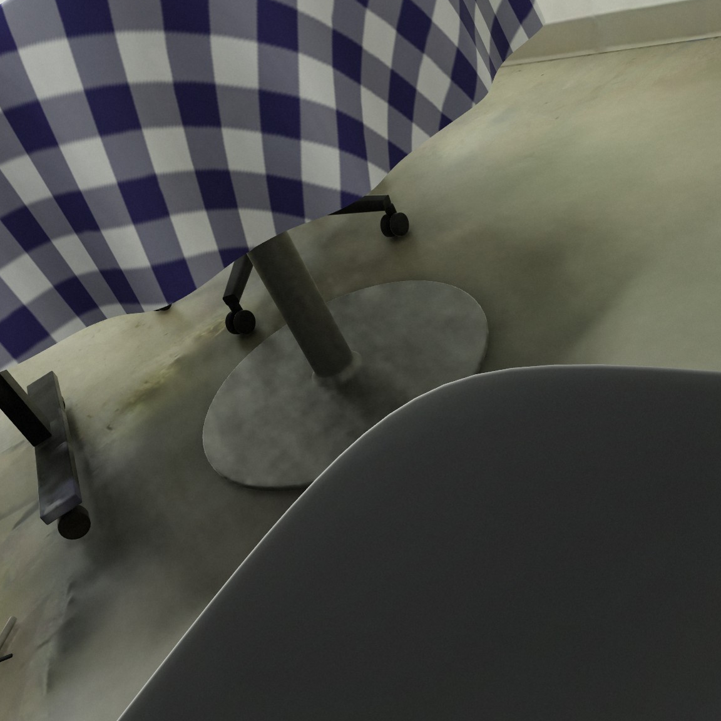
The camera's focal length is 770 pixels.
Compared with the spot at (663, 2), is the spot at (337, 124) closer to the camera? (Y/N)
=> Y
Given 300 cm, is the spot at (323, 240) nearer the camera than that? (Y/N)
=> Y
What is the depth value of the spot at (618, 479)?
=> 32.1 cm
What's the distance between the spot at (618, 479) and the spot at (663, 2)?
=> 199.6 cm
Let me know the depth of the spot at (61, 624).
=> 116.7 cm
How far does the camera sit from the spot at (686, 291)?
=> 117.2 cm
